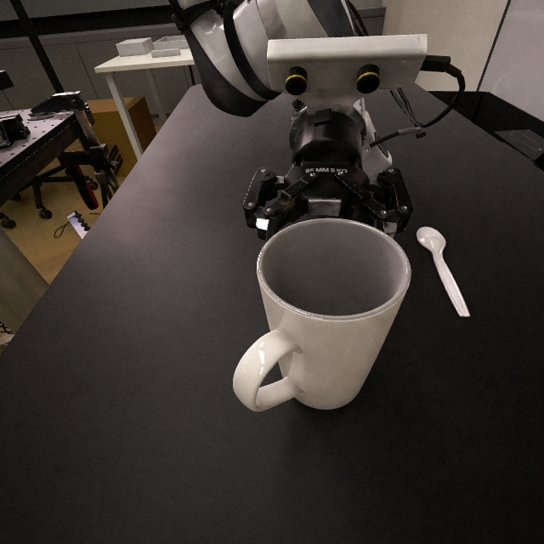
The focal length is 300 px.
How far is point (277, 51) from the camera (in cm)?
26.0
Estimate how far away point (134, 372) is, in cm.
27.1
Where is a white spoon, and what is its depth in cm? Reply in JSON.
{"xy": [437, 240], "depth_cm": 35.2}
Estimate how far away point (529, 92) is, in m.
1.004
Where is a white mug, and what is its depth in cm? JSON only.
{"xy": [320, 295], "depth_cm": 24.5}
